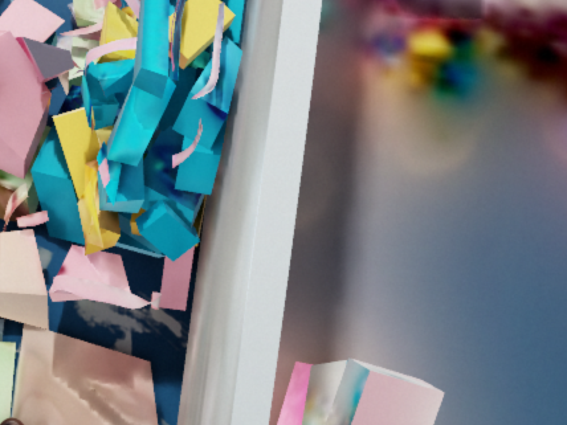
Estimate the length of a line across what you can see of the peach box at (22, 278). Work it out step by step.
Actual span ≈ 9.7 cm
Edges: (21, 321), (25, 230)
Span in pixels = √((25 - 21)² + (321 - 230)²) = 91 px
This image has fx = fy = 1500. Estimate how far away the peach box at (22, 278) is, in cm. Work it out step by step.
Depth = focal length · actual span / span in pixels = 1500 · 9.7 / 91 = 159.9 cm
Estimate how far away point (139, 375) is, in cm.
157.6
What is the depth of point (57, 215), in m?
1.553
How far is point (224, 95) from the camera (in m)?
1.385
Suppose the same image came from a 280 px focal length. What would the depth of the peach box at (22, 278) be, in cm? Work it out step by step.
Depth = focal length · actual span / span in pixels = 280 · 9.7 / 91 = 29.8 cm
